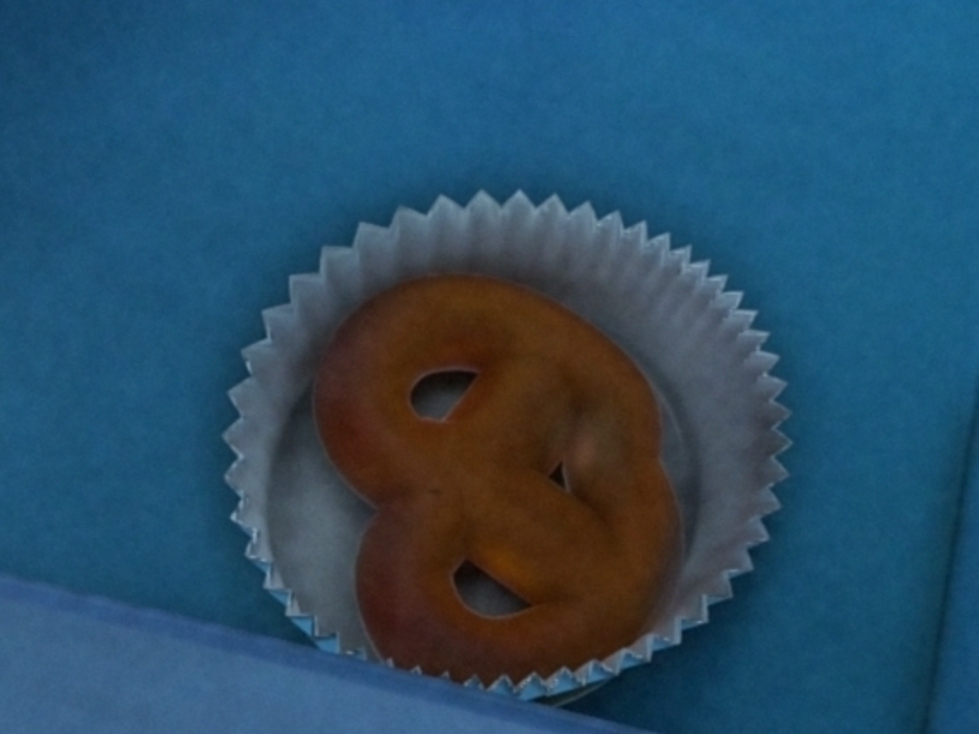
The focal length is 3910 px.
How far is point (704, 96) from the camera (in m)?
0.448
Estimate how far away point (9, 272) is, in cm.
43.1
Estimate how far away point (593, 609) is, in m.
0.410
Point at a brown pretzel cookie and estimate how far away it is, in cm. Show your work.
Position in the image: (562, 546)
Edges: (368, 504), (662, 436)
Size in the image = √((662 - 368)² + (504 - 436)²) = 302 px
Actual size ≈ 3.2 cm
Depth = focal length · actual size / size in the image = 3910 · 3.2 / 302 = 41.4 cm
